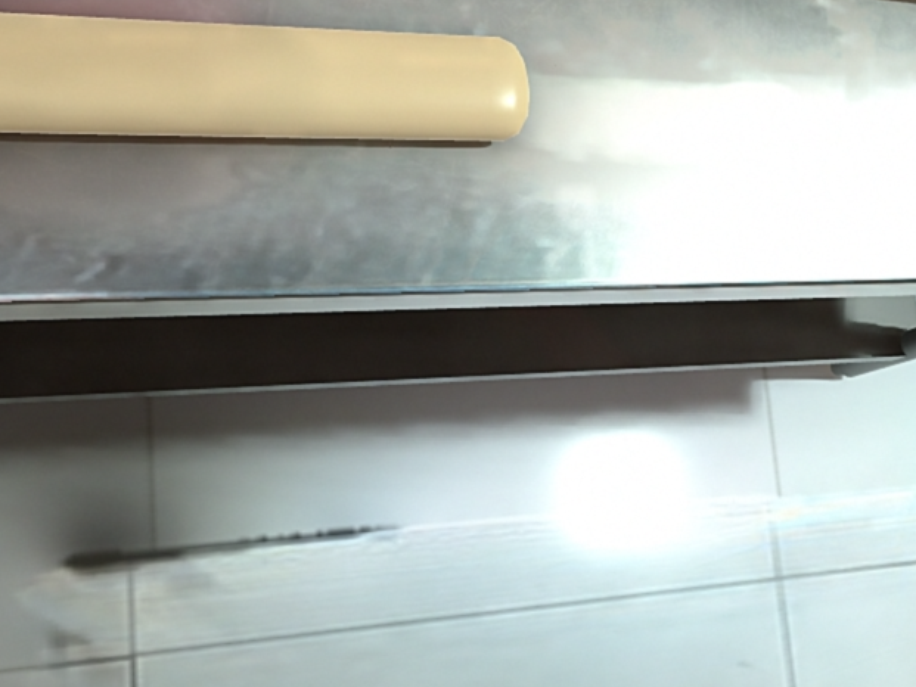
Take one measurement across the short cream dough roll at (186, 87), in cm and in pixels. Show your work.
Actual size ≈ 5.6 cm
Edge pixels: (185, 135), (188, 22)
Size in pixels = sqrt((188 - 185)^2 + (135 - 22)^2) = 113 px
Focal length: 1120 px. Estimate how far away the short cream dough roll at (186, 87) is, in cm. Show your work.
Distance = focal length * actual size / size in pixels = 1120 * 5.6 / 113 = 55.5 cm
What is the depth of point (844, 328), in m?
1.39
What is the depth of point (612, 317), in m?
1.29
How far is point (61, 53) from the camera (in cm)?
52.4
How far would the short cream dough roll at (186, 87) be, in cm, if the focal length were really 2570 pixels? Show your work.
Distance = focal length * actual size / size in pixels = 2570 * 5.6 / 113 = 127.4 cm
